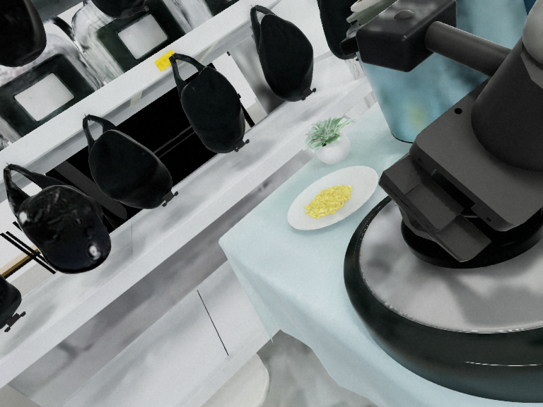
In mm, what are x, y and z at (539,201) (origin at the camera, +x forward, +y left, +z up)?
(150, -128, 1)

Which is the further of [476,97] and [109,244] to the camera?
[109,244]

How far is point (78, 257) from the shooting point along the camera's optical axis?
738mm

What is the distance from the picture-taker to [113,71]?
921 millimetres

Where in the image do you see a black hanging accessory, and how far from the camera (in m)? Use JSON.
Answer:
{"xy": [73, 250], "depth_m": 0.731}

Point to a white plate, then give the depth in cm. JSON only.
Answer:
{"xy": [296, 213], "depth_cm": 51.2}

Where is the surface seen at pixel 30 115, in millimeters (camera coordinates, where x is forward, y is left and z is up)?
(870, 663, 242)

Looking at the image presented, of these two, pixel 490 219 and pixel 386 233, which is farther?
pixel 386 233

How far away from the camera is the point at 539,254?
0.206 m

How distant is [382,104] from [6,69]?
96.3 cm

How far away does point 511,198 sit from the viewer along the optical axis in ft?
0.501

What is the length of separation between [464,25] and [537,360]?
1.019 feet

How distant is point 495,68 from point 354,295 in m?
0.194

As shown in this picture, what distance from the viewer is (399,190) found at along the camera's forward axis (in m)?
0.182

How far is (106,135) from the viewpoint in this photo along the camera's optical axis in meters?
0.703

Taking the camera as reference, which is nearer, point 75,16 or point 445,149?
point 445,149

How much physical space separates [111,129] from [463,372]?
79.5 centimetres

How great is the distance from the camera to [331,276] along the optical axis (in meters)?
0.366

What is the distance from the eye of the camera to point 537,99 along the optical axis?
0.410ft
